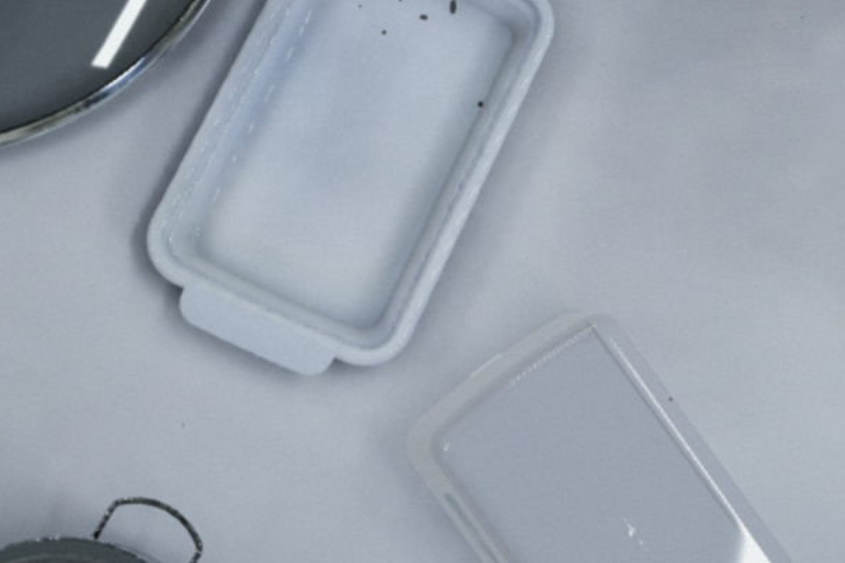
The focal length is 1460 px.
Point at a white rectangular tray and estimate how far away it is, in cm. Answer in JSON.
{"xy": [360, 55], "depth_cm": 55.7}
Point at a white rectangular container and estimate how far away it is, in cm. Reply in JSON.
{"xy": [650, 562], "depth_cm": 48.3}
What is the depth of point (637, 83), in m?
0.579
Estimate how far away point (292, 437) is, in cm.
53.2
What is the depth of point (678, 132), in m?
0.578
